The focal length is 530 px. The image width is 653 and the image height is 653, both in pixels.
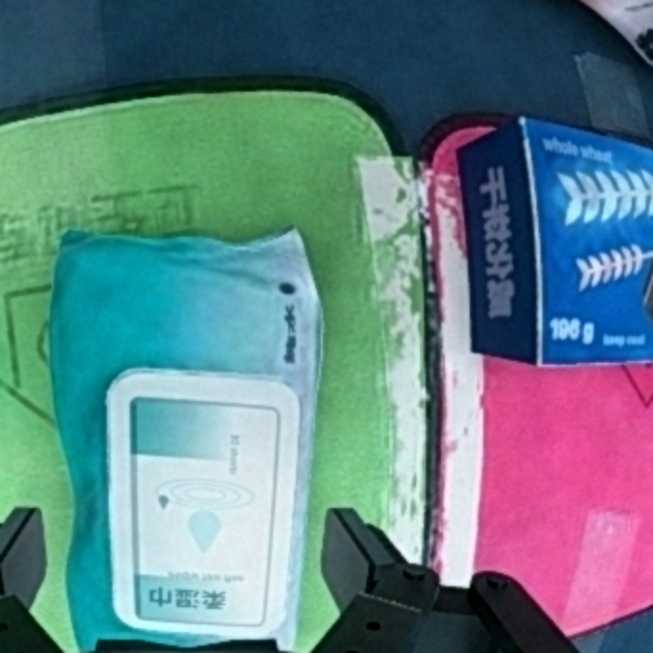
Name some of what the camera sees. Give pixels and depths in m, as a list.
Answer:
- teal wet wipes pack (235, 338): 0.175 m

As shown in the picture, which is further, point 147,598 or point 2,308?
point 2,308

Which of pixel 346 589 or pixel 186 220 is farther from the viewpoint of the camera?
pixel 186 220

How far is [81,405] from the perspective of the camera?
6.45 inches

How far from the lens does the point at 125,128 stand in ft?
0.65

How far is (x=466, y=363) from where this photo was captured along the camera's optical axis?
240mm

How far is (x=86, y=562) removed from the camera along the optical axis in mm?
164

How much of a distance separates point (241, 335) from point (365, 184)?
9.3 centimetres

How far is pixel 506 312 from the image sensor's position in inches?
8.22

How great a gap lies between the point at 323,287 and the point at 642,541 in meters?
0.26

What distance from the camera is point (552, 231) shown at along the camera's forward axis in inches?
7.40

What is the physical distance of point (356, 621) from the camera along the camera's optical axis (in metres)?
0.07

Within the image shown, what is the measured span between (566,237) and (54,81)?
212 millimetres

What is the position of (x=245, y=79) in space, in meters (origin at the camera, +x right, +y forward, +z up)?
(-0.028, 0.210, 0.107)

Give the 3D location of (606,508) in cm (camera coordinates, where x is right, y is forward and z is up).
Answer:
(17.1, 27.2, -9.3)

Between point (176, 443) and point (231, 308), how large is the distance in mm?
49

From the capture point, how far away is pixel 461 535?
0.801 feet

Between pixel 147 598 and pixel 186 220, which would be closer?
pixel 147 598
